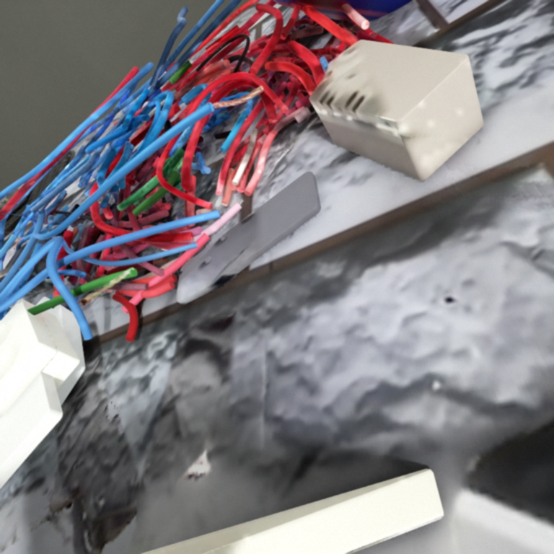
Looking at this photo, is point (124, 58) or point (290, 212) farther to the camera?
point (124, 58)

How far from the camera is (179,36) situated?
1126 mm

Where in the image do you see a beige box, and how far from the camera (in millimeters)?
[394,88], 113 millimeters

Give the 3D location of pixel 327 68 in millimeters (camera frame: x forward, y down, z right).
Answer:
(147, -81, 19)

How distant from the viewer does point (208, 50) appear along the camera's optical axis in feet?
0.821

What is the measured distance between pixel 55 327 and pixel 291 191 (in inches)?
4.71

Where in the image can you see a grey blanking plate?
(273, 224)

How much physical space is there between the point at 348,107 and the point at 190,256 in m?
0.085

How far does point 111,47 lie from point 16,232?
1155 millimetres

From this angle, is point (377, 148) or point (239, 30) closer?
point (377, 148)

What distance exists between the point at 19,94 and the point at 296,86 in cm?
145.9

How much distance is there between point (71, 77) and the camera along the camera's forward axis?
121.5 centimetres

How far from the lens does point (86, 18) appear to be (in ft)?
3.575

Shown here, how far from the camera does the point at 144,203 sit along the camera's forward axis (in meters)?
0.179

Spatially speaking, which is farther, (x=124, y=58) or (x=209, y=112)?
(x=124, y=58)

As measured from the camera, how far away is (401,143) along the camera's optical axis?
0.111 metres

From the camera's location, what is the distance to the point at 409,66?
0.115 meters

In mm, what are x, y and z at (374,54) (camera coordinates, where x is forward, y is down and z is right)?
(131, -77, 33)

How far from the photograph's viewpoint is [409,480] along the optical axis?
7.1 centimetres
